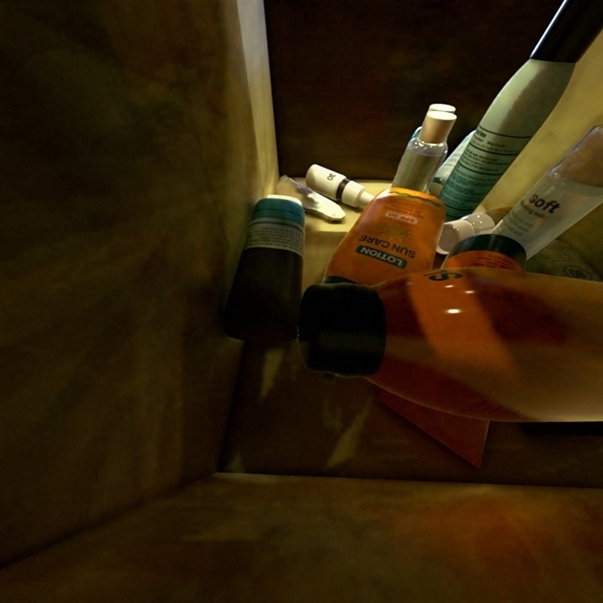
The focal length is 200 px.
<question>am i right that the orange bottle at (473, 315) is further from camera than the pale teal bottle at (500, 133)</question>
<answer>no</answer>
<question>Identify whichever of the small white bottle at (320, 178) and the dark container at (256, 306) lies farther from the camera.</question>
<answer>the small white bottle</answer>
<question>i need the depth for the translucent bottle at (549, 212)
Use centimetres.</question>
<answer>12.9 cm</answer>
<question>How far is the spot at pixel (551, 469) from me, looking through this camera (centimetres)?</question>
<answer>10.7 cm</answer>
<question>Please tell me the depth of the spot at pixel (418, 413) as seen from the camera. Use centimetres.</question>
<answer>10.9 cm</answer>
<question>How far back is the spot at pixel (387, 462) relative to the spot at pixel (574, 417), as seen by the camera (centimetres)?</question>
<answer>4.6 cm</answer>
